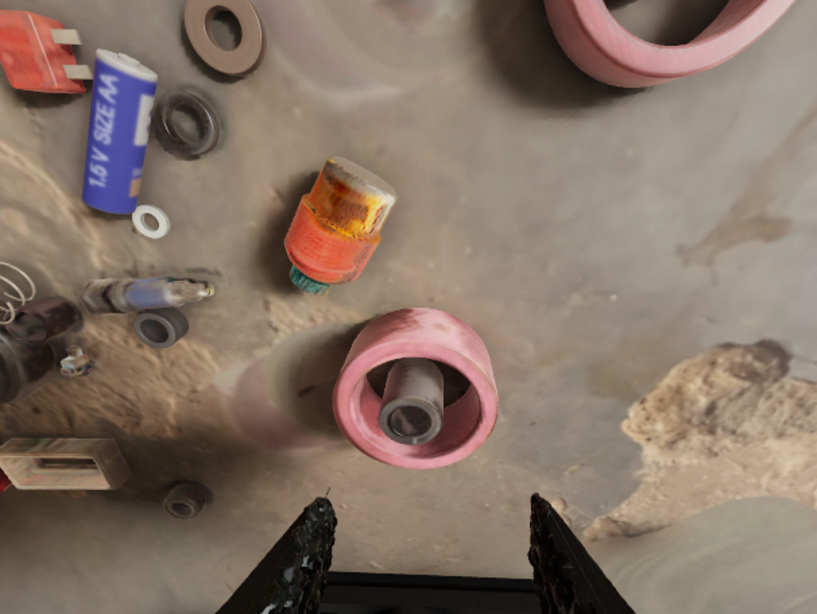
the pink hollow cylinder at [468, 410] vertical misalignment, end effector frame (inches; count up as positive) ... -0.7
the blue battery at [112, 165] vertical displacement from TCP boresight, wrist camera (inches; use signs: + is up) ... +3.5
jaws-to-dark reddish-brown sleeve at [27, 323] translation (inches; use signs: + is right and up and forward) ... -7.1, +0.9, +2.7
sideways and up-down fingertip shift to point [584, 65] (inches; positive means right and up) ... +2.0, +4.7
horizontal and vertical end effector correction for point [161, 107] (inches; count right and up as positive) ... -3.7, +4.2
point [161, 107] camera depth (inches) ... 4.7
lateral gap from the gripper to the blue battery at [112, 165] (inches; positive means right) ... -4.4
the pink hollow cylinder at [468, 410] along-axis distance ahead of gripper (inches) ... 2.4
